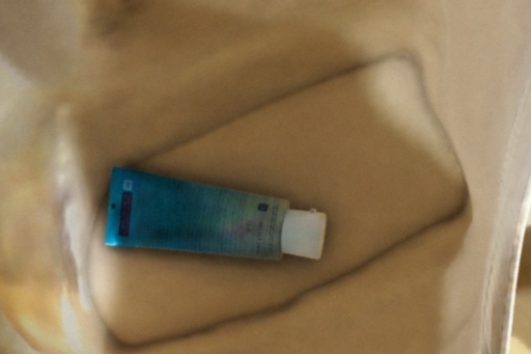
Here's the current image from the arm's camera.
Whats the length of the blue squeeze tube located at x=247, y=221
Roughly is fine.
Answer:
12 centimetres
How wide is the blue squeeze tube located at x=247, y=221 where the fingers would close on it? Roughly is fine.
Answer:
5 centimetres
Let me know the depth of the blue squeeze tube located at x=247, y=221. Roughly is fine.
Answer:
48 centimetres
